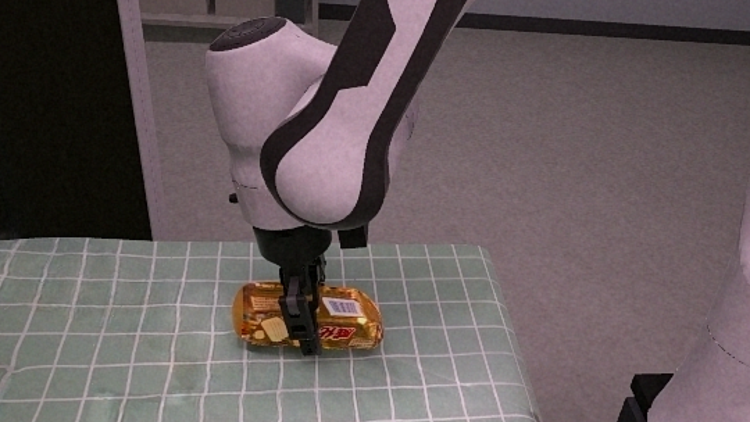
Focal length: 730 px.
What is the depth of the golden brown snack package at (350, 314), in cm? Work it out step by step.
True size ≈ 6.8 cm
Edges: (350, 288), (350, 348)
Size in the image = 348 - 288 = 60 px
Depth = focal length × true size / size in the image = 730 × 6.8 / 60 = 82.7 cm
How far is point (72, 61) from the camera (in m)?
0.974
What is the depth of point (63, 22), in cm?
94.1
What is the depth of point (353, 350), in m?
0.825
